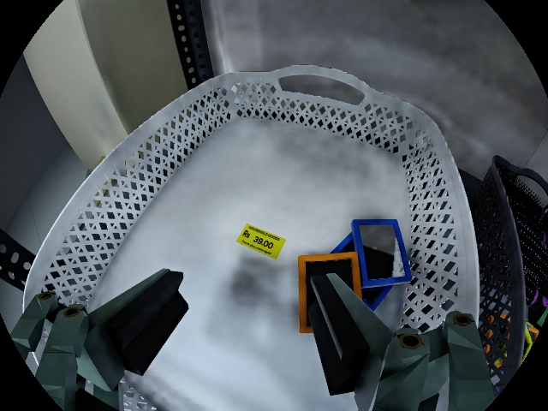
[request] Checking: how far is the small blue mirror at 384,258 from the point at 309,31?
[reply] 273 millimeters
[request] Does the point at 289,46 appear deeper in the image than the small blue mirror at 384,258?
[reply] yes
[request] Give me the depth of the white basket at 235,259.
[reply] 145 millimeters
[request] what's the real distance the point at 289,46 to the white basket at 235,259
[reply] 274 millimeters
